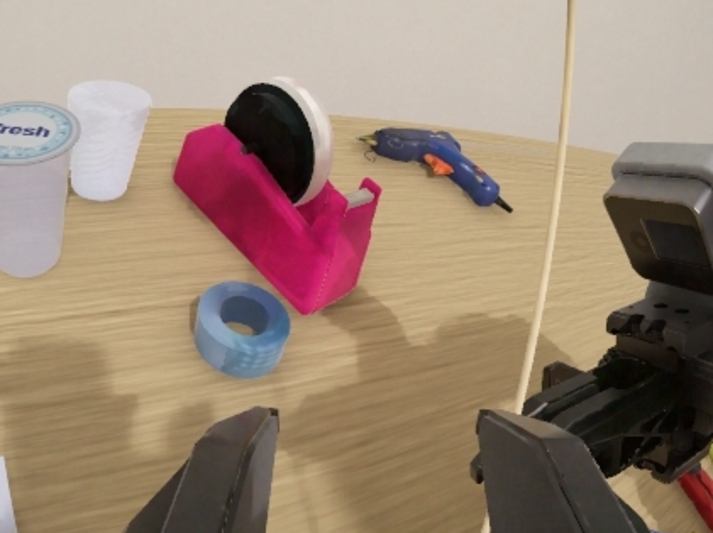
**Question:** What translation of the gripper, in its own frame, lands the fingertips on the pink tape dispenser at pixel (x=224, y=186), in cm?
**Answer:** left by 10.0 cm; up by 0.0 cm; forward by 29.1 cm

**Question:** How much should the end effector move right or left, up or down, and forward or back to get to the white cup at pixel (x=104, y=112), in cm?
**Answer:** left by 17.1 cm; up by 6.1 cm; forward by 24.5 cm

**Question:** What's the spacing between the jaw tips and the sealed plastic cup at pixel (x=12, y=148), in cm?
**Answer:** 25.0 cm

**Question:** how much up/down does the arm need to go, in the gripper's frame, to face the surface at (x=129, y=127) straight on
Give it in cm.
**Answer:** up by 4.9 cm

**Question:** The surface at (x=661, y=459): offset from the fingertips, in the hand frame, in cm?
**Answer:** right by 10.8 cm; down by 5.4 cm; forward by 4.8 cm

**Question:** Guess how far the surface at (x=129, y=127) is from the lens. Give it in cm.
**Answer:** 33.9 cm

